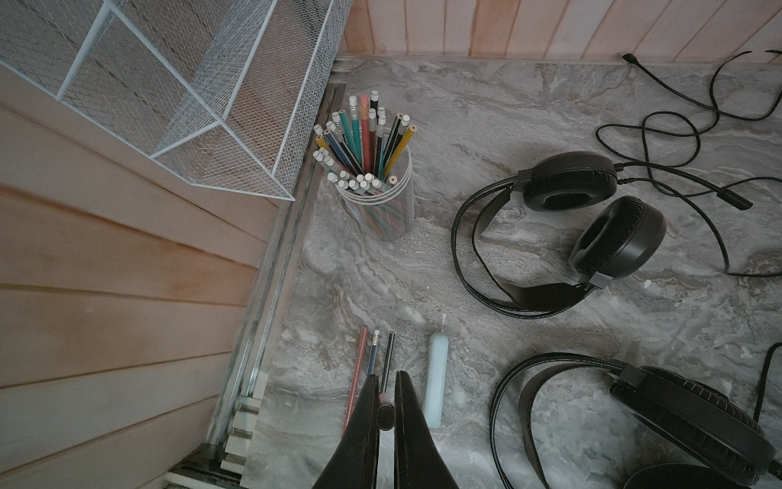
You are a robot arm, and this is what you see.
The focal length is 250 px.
The end effector points straight at the black headphones at pixel 693,409 after shifting 10 in to the right and 5 in down.
Projected onto the approach axis, the distance from the fingertips to the pencil at pixel 364,115 comes to 8 in.
In the tool frame, the pencil at pixel 364,115's up/down displacement from the approach line is 4 in up.
The horizontal offset in the image from the tool tip to the pencil at pixel 364,115 is 1 in to the left.
The range from the camera to the black headphones at pixel 693,409 is 9 in.
